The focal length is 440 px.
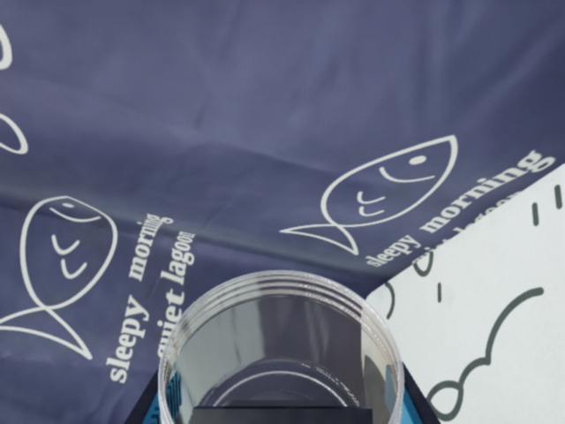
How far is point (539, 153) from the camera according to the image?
1.323 ft

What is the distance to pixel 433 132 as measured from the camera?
36.4 centimetres

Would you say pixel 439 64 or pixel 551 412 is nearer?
pixel 439 64

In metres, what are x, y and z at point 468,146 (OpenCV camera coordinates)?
(0.161, -0.057, 0.382)

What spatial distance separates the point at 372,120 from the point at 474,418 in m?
0.31

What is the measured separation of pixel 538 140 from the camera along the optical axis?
388mm

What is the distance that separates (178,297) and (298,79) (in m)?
0.37

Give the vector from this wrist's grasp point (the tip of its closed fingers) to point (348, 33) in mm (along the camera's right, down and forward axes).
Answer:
(44, -186, 124)

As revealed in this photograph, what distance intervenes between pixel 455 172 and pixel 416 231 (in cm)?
12.0

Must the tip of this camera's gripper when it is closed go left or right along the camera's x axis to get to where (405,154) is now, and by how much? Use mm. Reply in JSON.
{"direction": "right", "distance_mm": 106}

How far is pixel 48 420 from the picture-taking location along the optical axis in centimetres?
47.4

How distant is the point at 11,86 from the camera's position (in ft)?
1.07

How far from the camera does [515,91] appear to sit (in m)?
0.34

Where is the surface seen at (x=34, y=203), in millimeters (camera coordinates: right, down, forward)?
(-296, -10, 529)

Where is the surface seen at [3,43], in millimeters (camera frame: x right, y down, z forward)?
(-188, -113, 298)

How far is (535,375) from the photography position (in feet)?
1.28

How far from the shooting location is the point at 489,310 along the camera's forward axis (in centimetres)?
45.3

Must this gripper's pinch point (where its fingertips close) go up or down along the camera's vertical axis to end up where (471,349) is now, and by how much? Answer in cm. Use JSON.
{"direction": "down", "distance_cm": 7.7}

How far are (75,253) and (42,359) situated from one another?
128mm

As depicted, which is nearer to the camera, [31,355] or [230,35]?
[230,35]

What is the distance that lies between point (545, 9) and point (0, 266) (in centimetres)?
58.9

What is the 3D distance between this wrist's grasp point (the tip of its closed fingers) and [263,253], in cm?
45.7

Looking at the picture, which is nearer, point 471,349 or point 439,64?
point 439,64

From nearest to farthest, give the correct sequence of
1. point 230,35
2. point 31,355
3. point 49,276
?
point 230,35 → point 31,355 → point 49,276

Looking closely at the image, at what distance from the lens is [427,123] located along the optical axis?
0.36 metres

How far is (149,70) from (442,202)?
32.3 cm

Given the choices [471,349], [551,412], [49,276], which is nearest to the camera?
[551,412]
